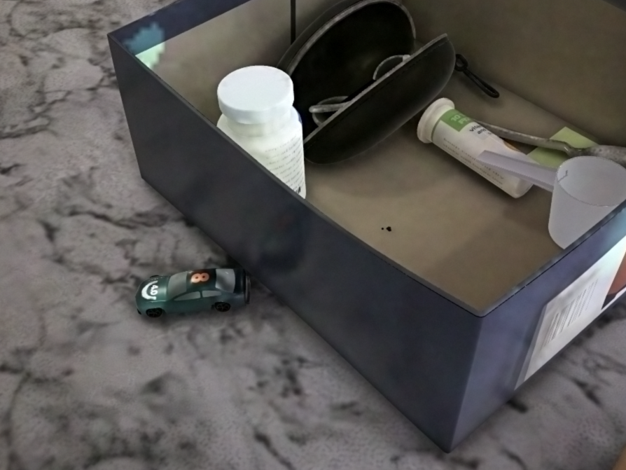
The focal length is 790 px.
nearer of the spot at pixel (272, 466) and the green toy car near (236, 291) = the spot at pixel (272, 466)
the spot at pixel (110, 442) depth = 0.44 m
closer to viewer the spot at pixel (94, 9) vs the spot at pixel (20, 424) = the spot at pixel (20, 424)
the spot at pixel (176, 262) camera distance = 0.52 m
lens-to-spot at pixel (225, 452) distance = 0.43 m
